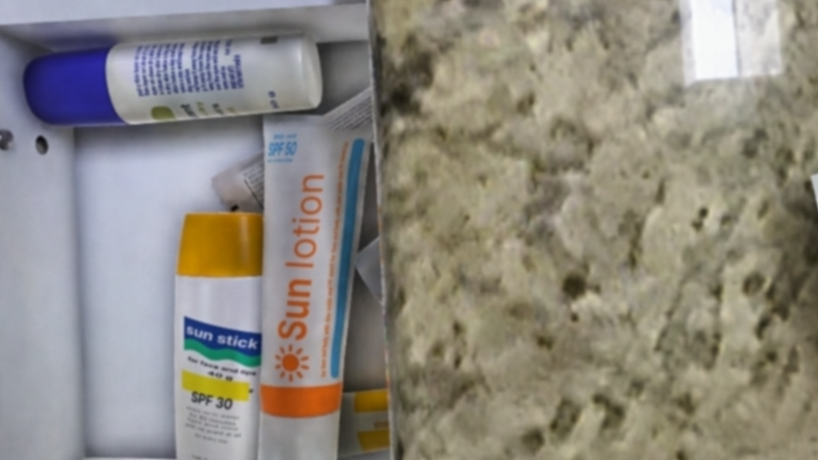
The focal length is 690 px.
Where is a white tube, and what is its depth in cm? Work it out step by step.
Location: (305, 310)
Edges: (314, 416), (318, 115)
Size in pixels = √((318 − 314)² + (416 − 115)²) = 301 px
True size ≈ 13.2 cm
Distance from the camera = focal length × true size / size in pixels = 690 × 13.2 / 301 = 30.3 cm
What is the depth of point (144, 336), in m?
0.328
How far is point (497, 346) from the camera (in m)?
0.202
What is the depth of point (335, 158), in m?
0.308
